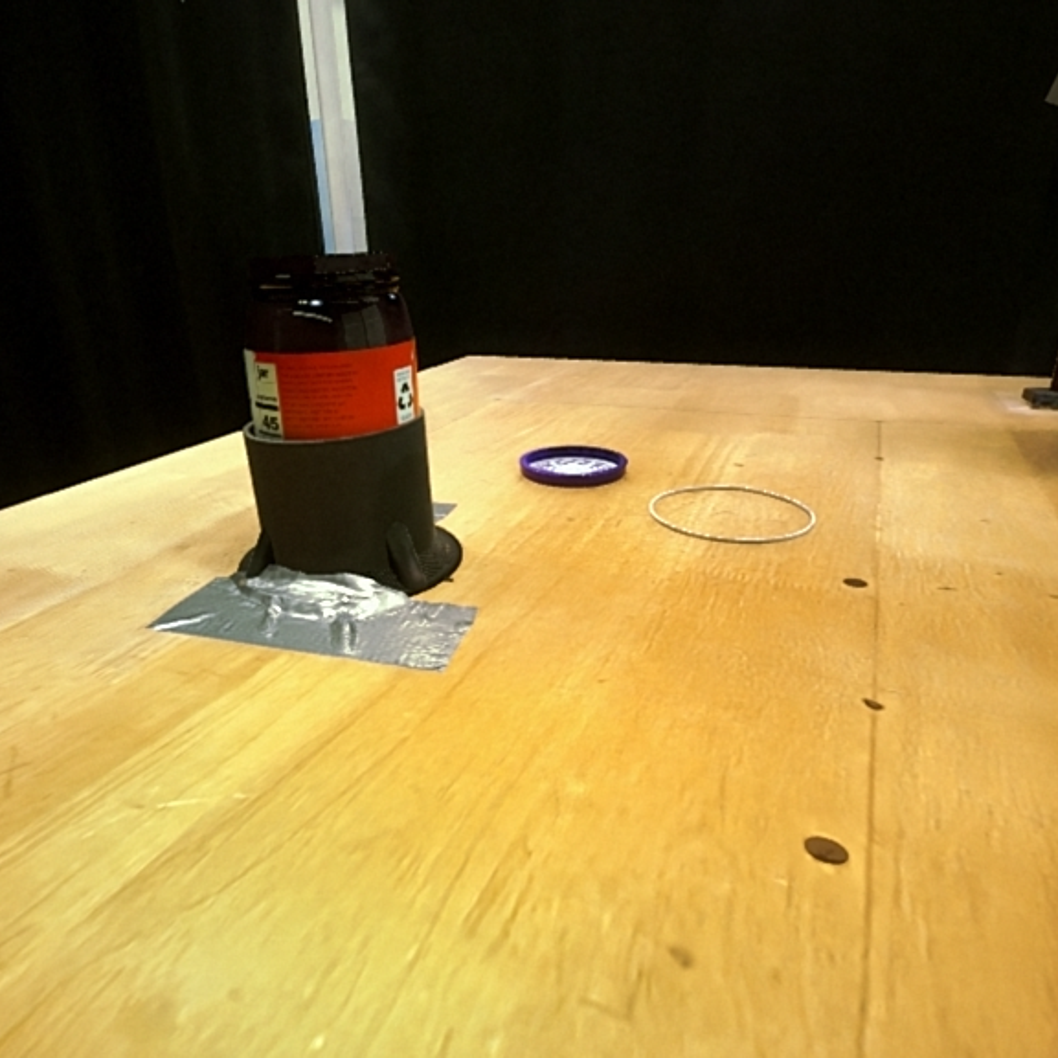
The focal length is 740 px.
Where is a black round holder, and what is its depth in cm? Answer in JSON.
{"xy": [377, 509], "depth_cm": 30.1}
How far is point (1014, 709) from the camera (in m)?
0.221
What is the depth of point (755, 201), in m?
0.802
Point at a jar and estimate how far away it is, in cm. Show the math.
Pixel: (326, 377)
Opposite edges: (324, 253), (335, 438)
Size in pixels = √((335 - 324)² + (438 - 253)²) = 185 px
Actual size ≈ 6.8 cm
Distance from the camera = focal length · actual size / size in pixels = 740 · 6.8 / 185 = 27.2 cm
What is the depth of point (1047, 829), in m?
0.178
